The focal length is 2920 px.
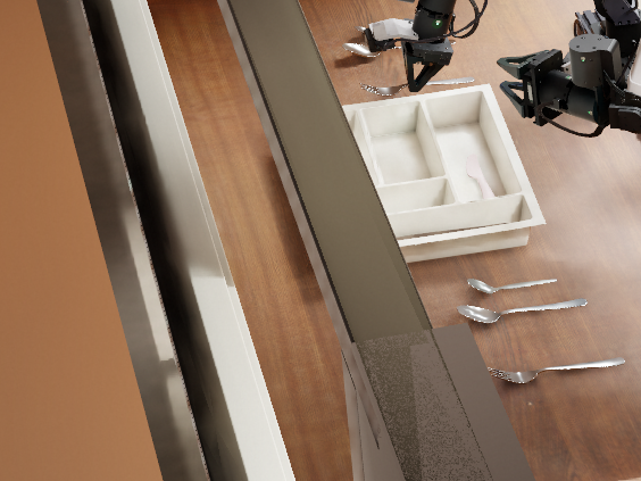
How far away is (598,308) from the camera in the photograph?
412.9 centimetres

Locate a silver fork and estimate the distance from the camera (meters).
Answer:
(519,378), 3.994 meters

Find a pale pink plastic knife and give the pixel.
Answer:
[473,167]

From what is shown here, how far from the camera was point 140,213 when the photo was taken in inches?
145.58

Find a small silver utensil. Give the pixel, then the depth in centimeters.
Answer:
(483, 285), 419.4 centimeters

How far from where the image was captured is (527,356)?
13.262 feet

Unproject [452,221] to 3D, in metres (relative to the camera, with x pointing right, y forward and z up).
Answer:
(0.196, 4.314, 0.029)

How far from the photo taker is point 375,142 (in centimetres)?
457.7

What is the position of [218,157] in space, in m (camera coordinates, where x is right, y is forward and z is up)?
(-0.160, 4.584, 0.130)

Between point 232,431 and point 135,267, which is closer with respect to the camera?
point 232,431

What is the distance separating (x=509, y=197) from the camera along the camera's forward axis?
431.2cm

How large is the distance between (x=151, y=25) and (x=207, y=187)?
421mm

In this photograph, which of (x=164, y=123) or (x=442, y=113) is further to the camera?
(x=442, y=113)

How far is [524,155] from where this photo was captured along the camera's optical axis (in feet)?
14.799

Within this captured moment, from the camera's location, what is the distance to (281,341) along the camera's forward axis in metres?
4.125

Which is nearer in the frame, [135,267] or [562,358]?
[562,358]

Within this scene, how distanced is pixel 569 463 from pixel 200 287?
1.969ft

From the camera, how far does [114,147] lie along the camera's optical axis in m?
6.147

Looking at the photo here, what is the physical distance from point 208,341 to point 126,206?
252.3 cm

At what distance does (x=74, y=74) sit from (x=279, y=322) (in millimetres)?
2372
